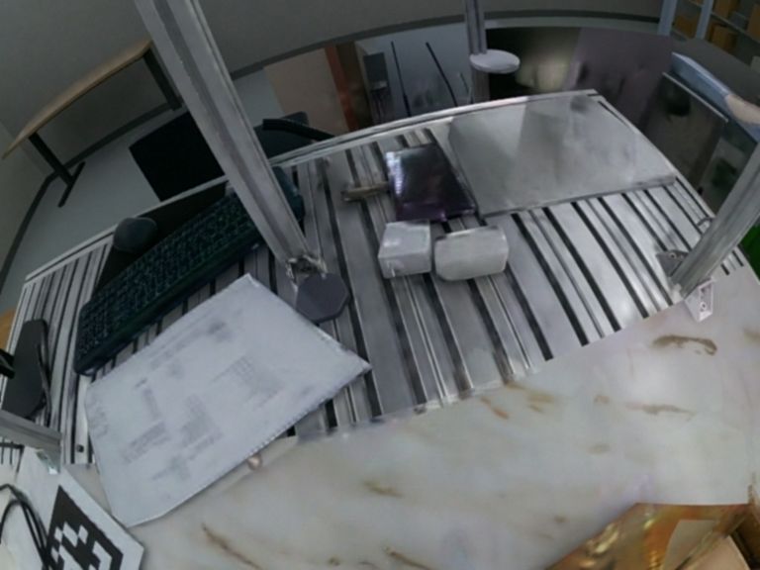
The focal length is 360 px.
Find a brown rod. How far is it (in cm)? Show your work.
Location: (385, 187)
Endpoints: (341, 197), (389, 185)
Apparent span = √((389 - 341)² + (197 - 185)²) = 49 px
Real span ≈ 5.9 cm
Depth = focal length × real span / apparent span = 360 × 5.9 / 49 = 43.3 cm
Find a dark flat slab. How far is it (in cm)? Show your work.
Location: (416, 172)
Endpoints: (390, 192), (459, 177)
Apparent span = √((459 - 390)² + (192 - 177)²) = 71 px
Real span ≈ 8.4 cm
Depth = focal length × real span / apparent span = 360 × 8.4 / 71 = 42.6 cm
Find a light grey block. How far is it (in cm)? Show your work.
Location: (403, 237)
Endpoints: (401, 221), (408, 274)
Apparent span = √((408 - 401)² + (274 - 221)²) = 53 px
Real span ≈ 5.3 cm
Depth = focal length × real span / apparent span = 360 × 5.3 / 53 = 36.0 cm
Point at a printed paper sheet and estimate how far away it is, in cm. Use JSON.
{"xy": [184, 399], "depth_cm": 32.2}
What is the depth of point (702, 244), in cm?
24.5
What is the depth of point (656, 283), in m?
0.32
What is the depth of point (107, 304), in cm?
38.6
